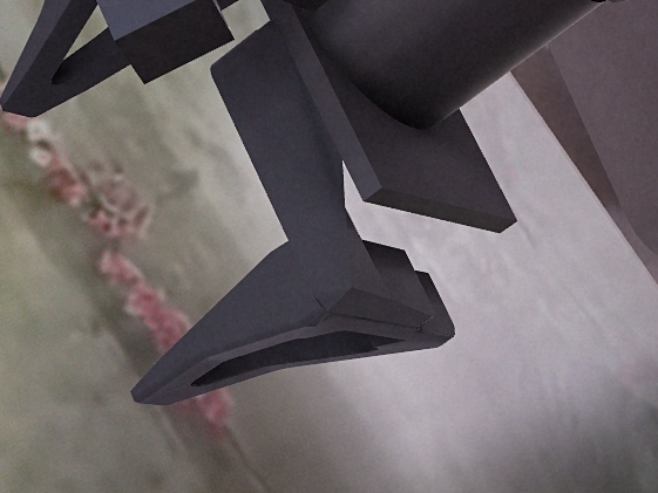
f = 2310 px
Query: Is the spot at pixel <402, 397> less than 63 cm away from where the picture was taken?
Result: no
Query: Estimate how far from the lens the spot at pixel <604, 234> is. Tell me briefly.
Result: That's 97.8 cm.
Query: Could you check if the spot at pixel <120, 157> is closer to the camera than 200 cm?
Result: yes
